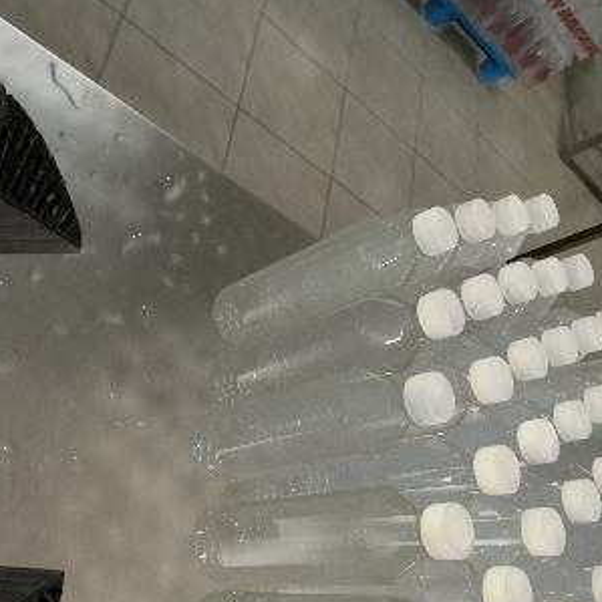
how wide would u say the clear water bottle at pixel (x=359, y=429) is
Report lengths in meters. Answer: Looks like 0.054 metres.
